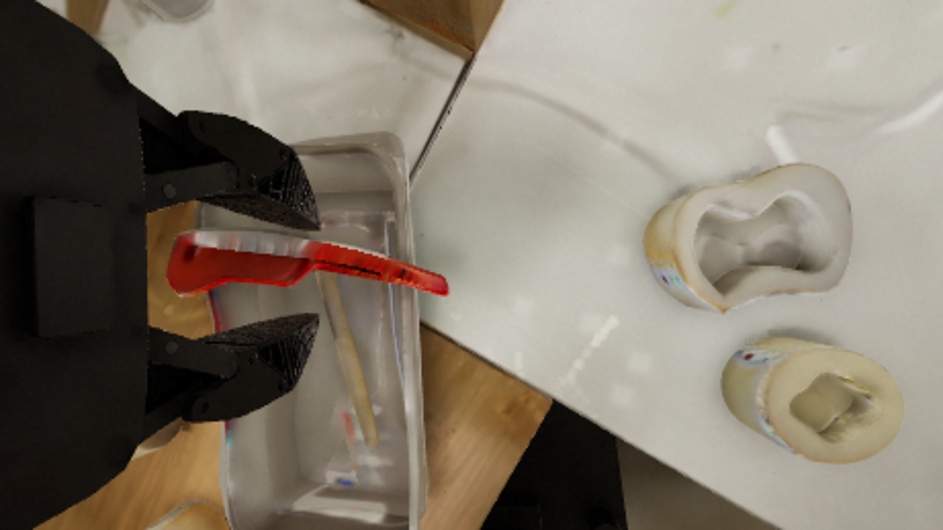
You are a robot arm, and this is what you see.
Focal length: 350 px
How wide must the gripper open to fit around the white silicone mold seen at (727, 242), in cm? -> 6.3 cm
what is distance between the cream silicone mold seen at (806, 404) and the white silicone mold seen at (727, 242)
(in cm) -> 10.1 cm
camera to the cream silicone mold seen at (806, 404) distance pls
(in cm) -> 19.9 cm
